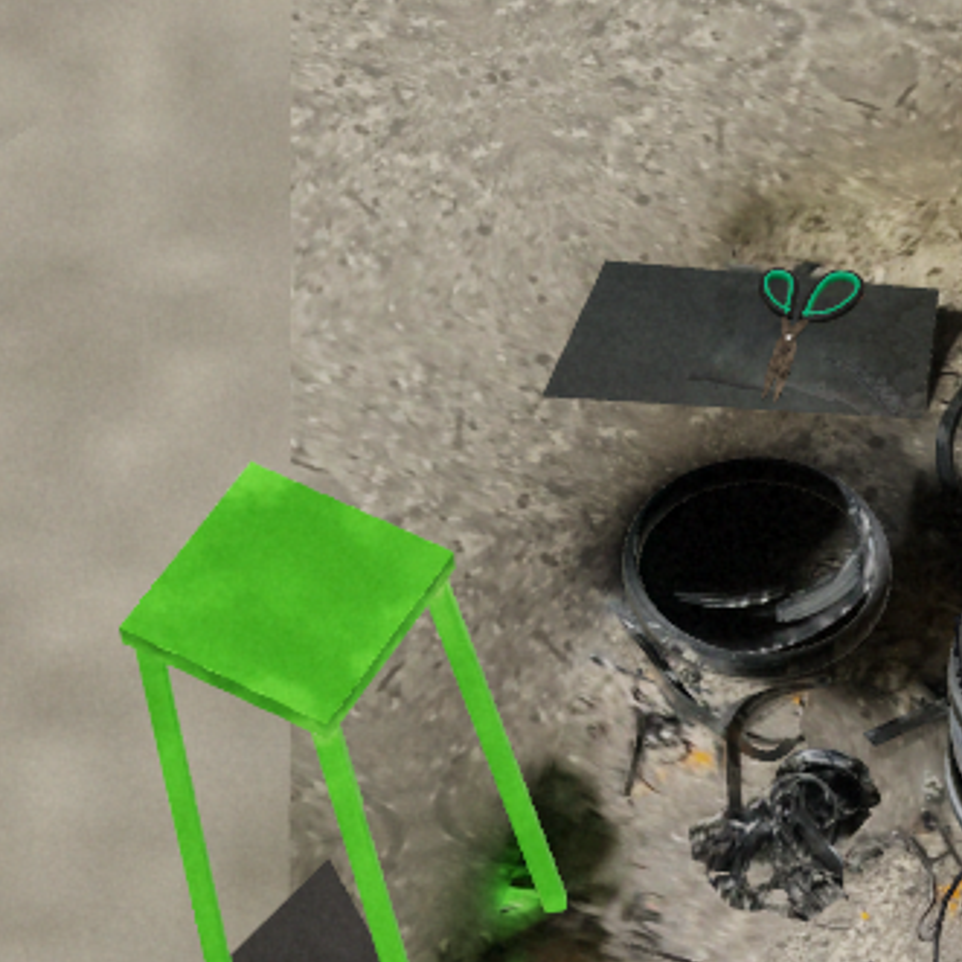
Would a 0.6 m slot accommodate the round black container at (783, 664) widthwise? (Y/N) Y
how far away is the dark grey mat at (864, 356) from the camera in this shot 3.97 m from the camera.
